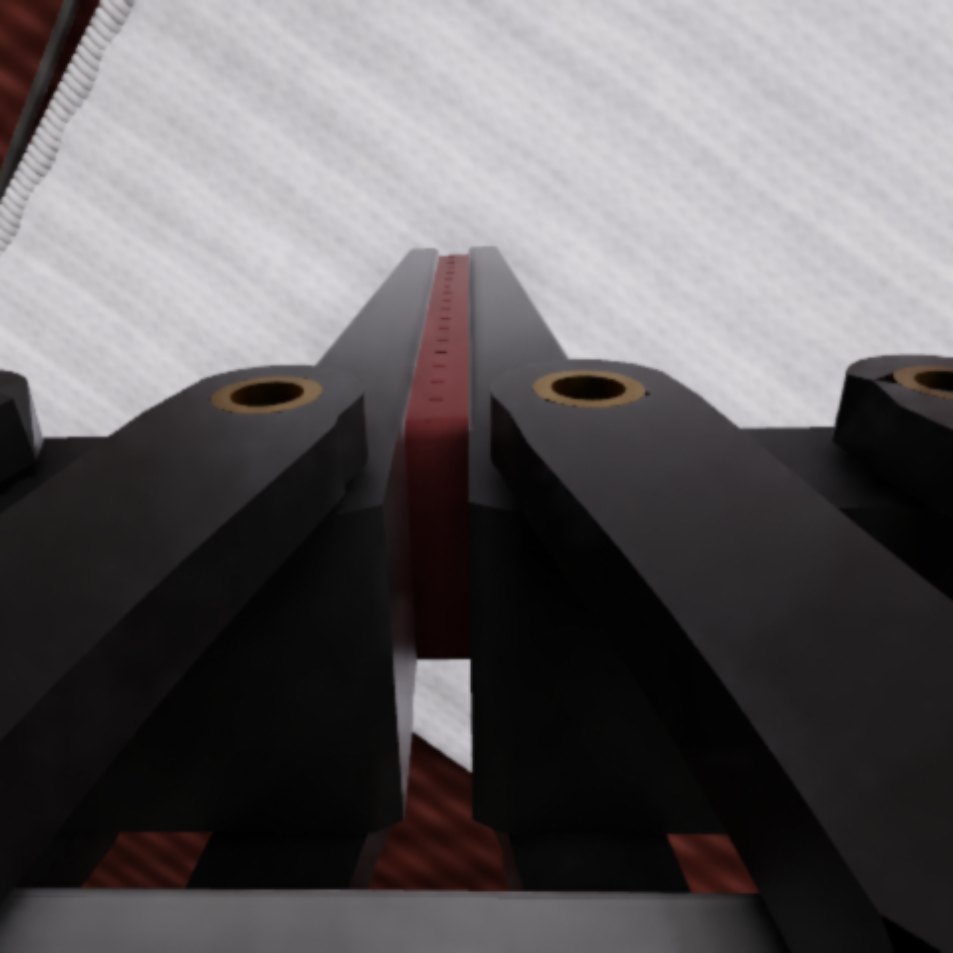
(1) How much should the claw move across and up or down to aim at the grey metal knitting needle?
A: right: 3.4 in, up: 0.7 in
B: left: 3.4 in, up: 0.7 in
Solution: B: left: 3.4 in, up: 0.7 in
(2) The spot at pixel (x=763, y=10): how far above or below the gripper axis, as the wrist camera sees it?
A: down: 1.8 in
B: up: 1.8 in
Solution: B: up: 1.8 in
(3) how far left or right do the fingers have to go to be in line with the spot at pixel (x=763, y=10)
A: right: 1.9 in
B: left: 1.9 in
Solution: A: right: 1.9 in
